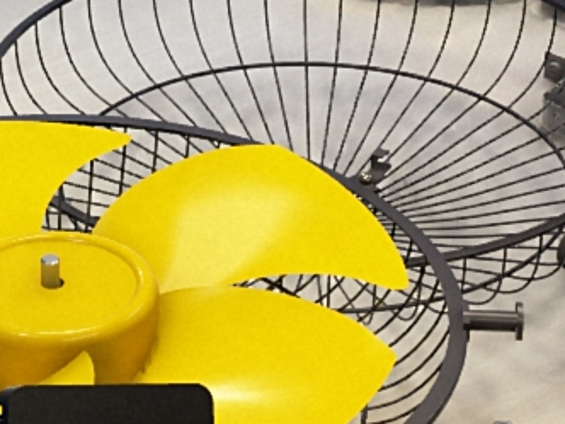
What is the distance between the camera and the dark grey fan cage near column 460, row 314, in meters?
around 1.19 meters
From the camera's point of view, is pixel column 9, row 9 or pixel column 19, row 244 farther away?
pixel column 9, row 9
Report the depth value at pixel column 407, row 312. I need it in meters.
around 1.42 meters
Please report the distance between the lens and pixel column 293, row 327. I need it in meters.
around 1.17 meters
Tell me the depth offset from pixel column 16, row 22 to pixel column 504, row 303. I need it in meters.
around -0.22 meters
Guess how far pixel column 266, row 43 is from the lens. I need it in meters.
around 1.63 meters
